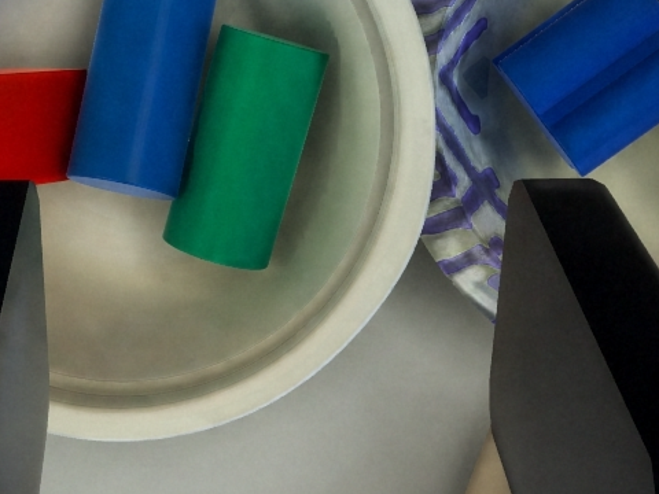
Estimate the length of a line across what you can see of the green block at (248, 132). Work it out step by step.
Actual span ≈ 5.9 cm
Opposite edges: (212, 261), (276, 37)
Span in the image = √((276 - 212)² + (261 - 37)²) = 233 px
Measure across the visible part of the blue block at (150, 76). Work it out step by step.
Actual span ≈ 2.9 cm
Opposite edges: (89, 64), (198, 87)
Span in the image = √((198 - 89)² + (87 - 64)²) = 111 px
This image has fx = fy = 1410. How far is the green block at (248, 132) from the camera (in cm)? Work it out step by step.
Distance = focal length × actual span / span in the image = 1410 × 5.9 / 233 = 35.7 cm
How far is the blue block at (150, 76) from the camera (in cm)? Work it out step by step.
Distance = focal length × actual span / span in the image = 1410 × 2.9 / 111 = 36.8 cm
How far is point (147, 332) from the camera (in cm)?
37.6
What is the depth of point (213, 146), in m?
0.357
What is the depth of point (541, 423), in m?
0.094
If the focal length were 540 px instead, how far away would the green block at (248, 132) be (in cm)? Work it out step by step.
Distance = focal length × actual span / span in the image = 540 × 5.9 / 233 = 13.7 cm
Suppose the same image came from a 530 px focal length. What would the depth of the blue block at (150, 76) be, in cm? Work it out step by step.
Distance = focal length × actual span / span in the image = 530 × 2.9 / 111 = 13.8 cm
